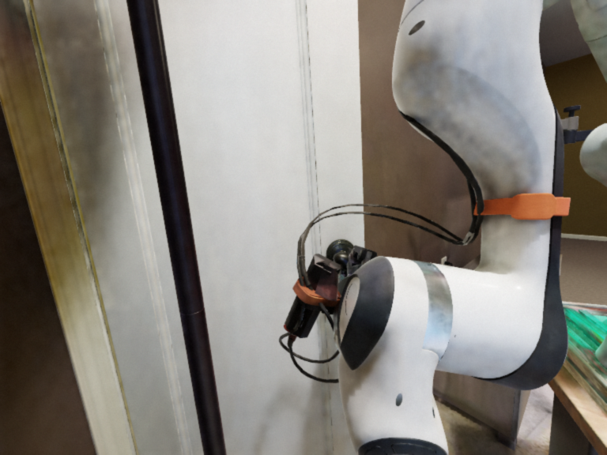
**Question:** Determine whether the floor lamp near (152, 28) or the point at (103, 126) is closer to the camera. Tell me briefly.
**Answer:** The floor lamp near (152, 28), it seems.

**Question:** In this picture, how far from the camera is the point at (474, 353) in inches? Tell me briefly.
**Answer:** I'd say 7 inches.

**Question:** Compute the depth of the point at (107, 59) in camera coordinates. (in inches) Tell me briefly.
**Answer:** Estimated at 18 inches.

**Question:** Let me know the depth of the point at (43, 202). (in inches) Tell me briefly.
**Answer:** The depth is 18 inches.

